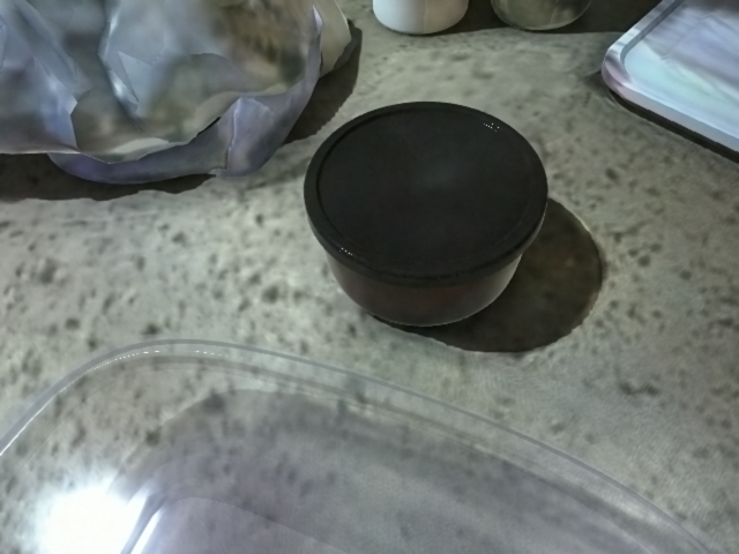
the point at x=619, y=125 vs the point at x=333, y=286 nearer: the point at x=333, y=286
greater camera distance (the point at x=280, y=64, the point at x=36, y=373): the point at x=280, y=64
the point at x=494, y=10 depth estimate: 385 mm
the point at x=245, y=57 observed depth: 280 mm
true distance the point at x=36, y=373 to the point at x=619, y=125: 346 mm
